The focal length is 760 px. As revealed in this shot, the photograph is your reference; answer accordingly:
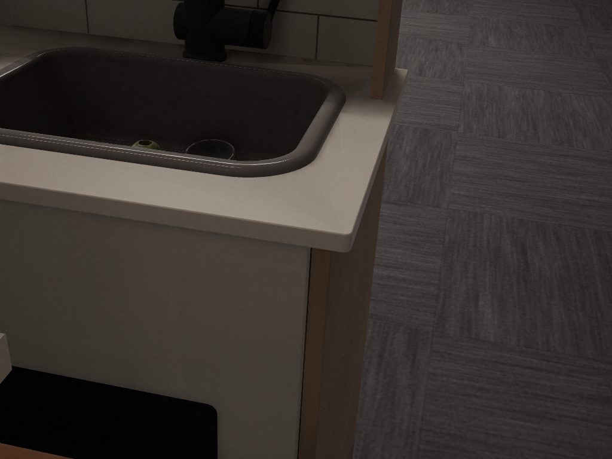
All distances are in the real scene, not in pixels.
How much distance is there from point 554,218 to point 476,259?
30.2cm

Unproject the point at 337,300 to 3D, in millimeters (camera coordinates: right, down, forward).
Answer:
(18, 40, 429)

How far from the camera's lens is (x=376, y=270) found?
1.54 metres

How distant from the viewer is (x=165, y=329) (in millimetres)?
417

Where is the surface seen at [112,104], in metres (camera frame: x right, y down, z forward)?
(-0.150, -0.096, 0.588)

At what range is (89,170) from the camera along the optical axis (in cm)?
40.5

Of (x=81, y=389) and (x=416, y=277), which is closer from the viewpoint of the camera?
(x=81, y=389)

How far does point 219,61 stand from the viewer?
1.903 feet

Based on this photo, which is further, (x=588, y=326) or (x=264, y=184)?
(x=588, y=326)

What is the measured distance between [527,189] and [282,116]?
146.4 cm

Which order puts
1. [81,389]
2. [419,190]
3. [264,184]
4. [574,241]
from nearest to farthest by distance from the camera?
1. [264,184]
2. [81,389]
3. [574,241]
4. [419,190]

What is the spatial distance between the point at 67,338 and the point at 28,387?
0.05 meters

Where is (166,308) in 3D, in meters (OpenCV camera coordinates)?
(-0.075, 0.042, 0.410)

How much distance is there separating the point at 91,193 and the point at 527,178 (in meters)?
1.73

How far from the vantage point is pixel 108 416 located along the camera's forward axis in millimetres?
456

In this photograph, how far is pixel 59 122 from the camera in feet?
1.88

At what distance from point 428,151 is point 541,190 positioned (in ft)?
1.10

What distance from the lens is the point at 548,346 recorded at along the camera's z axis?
1347mm

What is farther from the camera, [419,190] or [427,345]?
[419,190]

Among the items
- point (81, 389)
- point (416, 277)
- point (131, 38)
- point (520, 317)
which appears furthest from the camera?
point (416, 277)

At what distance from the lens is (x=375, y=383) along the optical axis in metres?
1.24

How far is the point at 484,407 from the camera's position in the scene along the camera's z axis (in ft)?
3.93

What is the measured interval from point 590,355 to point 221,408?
105.4 centimetres
